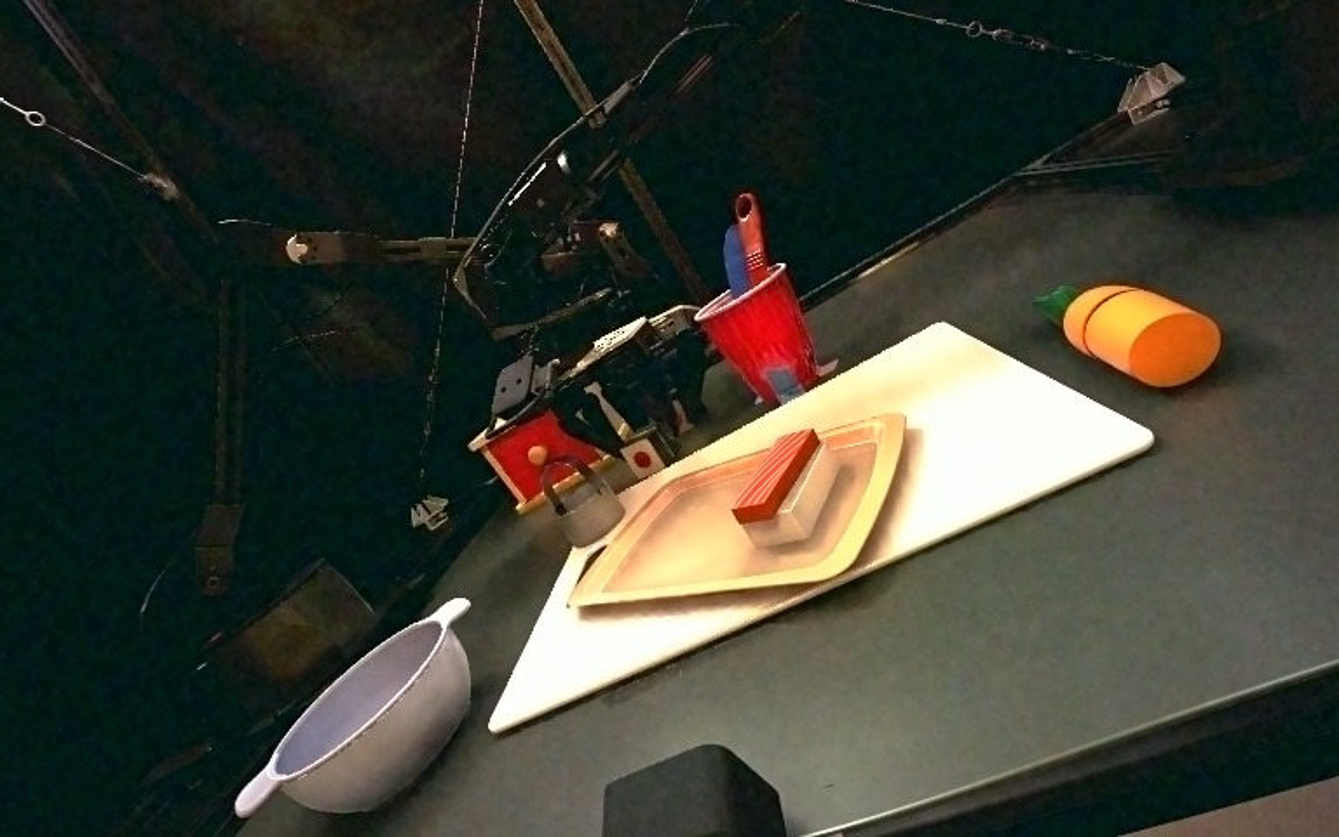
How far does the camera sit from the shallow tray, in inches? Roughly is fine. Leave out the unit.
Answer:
17
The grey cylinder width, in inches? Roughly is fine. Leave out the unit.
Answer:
2
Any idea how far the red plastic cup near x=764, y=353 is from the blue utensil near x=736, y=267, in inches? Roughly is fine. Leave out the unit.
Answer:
4
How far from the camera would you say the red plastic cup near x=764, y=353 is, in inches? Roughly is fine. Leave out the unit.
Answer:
22
